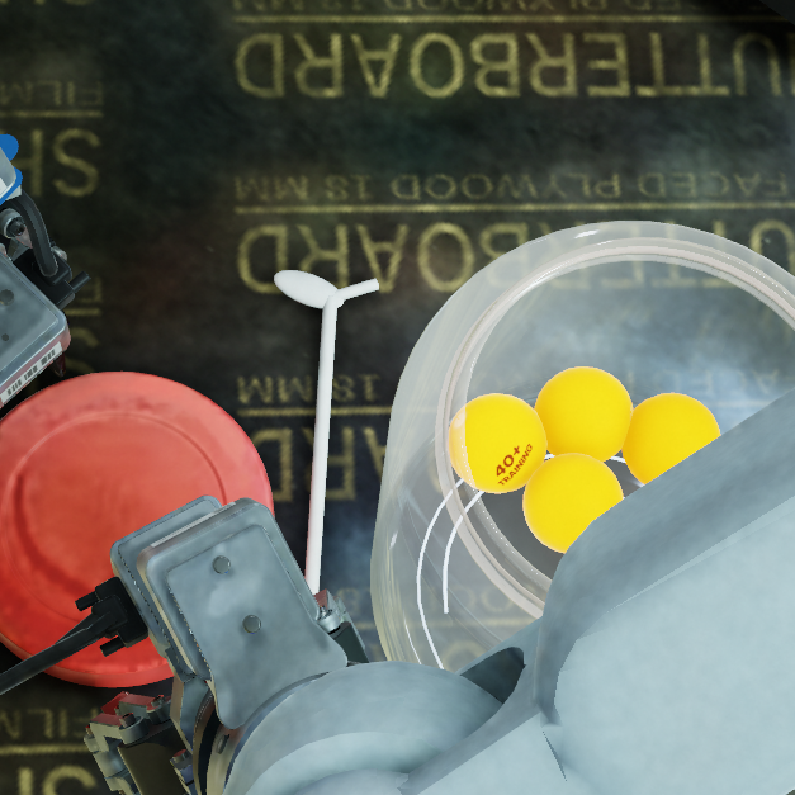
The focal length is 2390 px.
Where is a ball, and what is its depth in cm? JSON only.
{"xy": [591, 417], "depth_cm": 97.2}
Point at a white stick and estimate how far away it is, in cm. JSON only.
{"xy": [296, 283], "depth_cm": 101.8}
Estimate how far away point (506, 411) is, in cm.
97.0
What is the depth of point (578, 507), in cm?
95.8
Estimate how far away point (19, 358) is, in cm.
82.5
